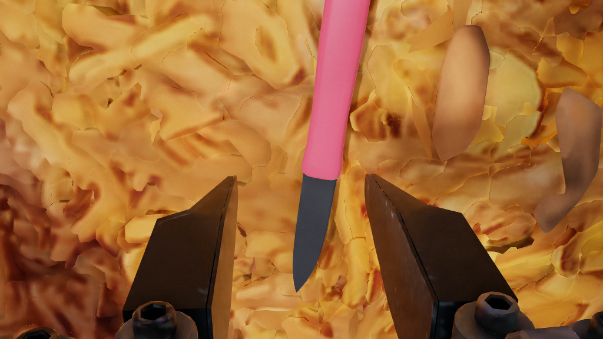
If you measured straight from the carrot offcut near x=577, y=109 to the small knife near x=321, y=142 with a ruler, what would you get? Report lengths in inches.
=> 4.3 inches
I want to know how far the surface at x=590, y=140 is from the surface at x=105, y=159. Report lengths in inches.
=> 9.2 inches
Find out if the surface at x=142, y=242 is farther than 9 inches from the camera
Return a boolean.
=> true
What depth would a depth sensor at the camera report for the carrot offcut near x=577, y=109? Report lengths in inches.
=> 9.4 inches
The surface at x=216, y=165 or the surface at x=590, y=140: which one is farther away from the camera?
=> the surface at x=216, y=165
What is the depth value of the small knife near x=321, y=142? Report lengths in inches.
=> 9.8 inches
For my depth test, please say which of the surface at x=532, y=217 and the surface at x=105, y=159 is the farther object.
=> the surface at x=105, y=159
